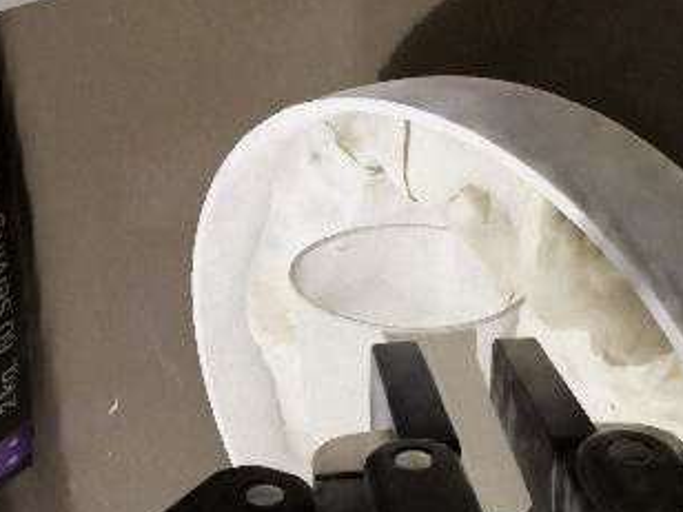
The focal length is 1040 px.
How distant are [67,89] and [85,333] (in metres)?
0.136

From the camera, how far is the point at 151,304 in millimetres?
457

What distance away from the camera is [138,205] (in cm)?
43.5

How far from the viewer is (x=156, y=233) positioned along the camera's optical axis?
43.2 centimetres

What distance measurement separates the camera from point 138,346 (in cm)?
48.2

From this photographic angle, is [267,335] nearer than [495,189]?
No

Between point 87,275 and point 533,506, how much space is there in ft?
1.262

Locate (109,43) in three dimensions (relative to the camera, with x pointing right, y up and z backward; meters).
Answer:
(-0.091, 0.084, -0.407)

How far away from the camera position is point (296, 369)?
294 mm

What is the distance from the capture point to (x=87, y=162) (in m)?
0.457

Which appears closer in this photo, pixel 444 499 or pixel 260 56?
pixel 444 499

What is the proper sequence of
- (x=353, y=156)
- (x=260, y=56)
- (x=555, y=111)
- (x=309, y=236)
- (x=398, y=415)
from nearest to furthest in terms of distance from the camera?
(x=398, y=415) → (x=555, y=111) → (x=353, y=156) → (x=309, y=236) → (x=260, y=56)

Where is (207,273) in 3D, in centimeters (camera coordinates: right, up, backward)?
(-3.6, -0.5, -27.5)

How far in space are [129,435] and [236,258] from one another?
27.5cm

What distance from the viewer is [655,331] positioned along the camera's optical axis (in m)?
0.185

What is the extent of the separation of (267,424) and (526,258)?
126 mm

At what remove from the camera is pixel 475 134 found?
0.605 feet
